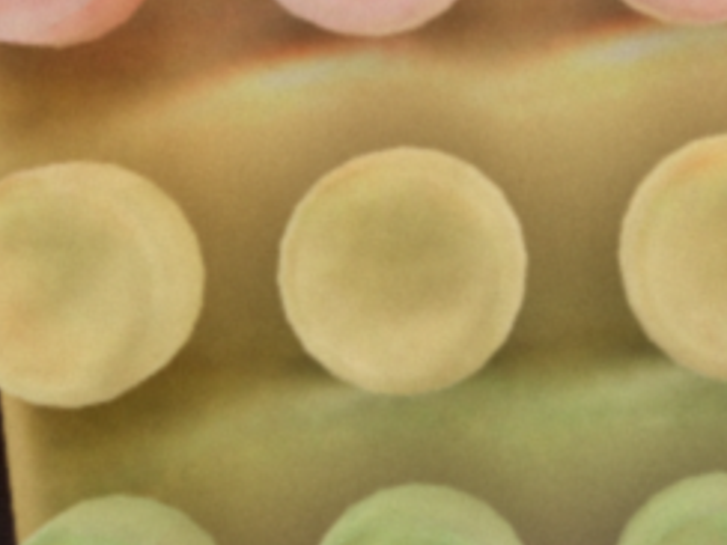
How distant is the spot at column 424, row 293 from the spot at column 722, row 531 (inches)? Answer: Approx. 0.8 inches.
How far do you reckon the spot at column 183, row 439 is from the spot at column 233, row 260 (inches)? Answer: Approx. 0.4 inches.
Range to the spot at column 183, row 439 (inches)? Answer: Approx. 3.7 inches.
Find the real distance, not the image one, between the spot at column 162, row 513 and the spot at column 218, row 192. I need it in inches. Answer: Approx. 0.7 inches.
